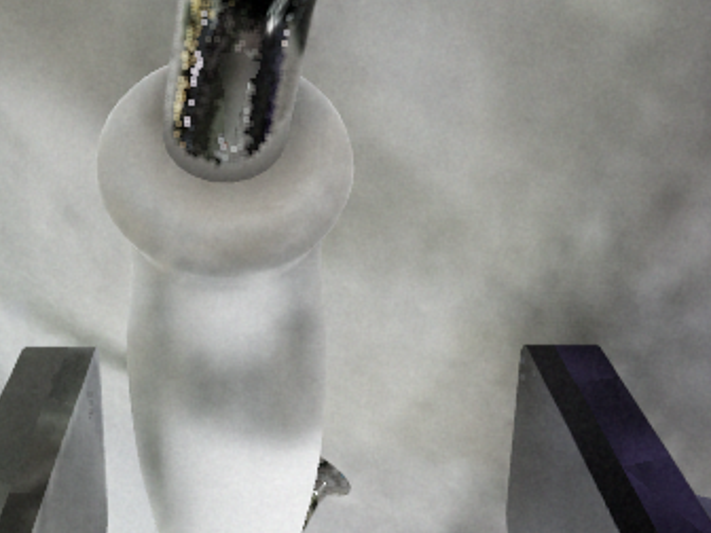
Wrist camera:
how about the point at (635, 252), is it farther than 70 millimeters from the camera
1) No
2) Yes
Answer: 2
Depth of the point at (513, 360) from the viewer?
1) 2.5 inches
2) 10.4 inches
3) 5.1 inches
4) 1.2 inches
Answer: 3
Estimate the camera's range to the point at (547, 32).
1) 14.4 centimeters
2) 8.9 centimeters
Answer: 2
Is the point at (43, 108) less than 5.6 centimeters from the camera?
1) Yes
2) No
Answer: 2
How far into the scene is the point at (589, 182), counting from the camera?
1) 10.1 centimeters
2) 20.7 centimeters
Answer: 1
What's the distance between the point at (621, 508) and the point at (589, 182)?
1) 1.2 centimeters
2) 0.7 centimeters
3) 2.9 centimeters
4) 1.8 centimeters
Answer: 3
